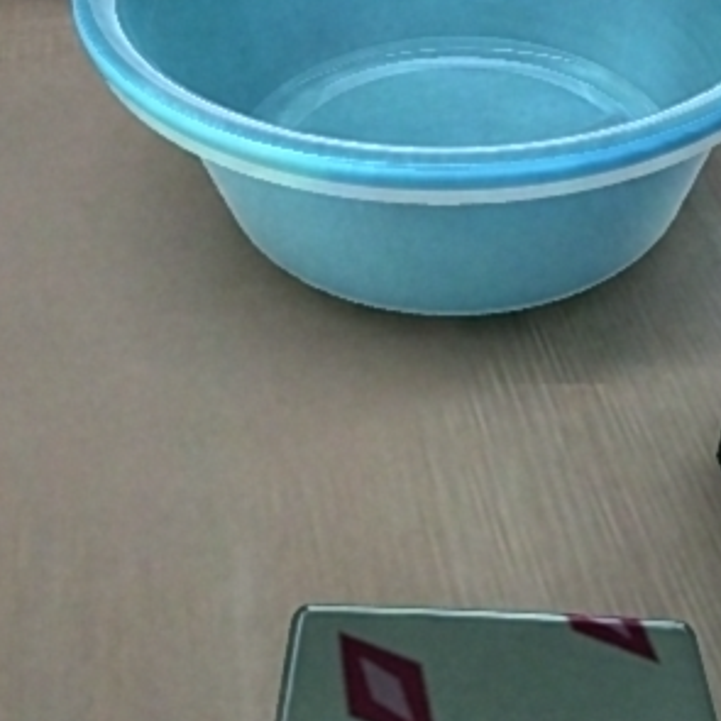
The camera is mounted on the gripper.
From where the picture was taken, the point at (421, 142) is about 43.4 cm away.
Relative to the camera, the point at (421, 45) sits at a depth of 48.1 cm.
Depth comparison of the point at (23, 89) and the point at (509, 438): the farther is the point at (23, 89).
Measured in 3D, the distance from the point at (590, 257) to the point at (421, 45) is 17.7 cm.
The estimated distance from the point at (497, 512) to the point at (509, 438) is 2.8 cm.
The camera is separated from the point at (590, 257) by 34.6 cm.
